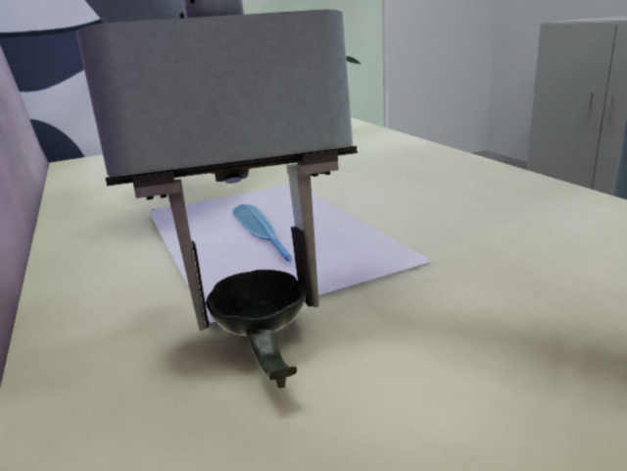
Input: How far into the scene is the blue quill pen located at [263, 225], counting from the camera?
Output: approximately 53.2 cm
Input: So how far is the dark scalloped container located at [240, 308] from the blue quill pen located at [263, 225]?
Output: approximately 18.4 cm
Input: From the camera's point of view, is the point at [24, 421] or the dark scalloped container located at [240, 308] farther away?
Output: the dark scalloped container located at [240, 308]
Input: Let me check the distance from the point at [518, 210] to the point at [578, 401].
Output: approximately 29.7 cm
